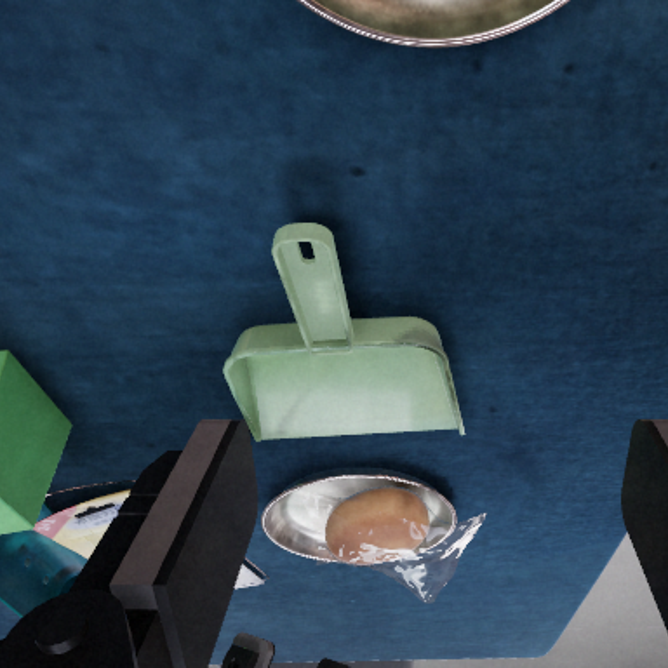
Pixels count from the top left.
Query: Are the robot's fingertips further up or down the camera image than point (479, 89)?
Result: down
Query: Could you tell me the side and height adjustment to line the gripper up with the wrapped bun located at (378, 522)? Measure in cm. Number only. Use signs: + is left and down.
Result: [3.2, 22.7]
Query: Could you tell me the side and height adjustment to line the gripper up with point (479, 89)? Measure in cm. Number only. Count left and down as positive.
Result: [-1.8, -4.3]
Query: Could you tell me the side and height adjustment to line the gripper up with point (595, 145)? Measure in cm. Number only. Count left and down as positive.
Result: [-6.6, -2.1]
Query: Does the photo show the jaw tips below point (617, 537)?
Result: no
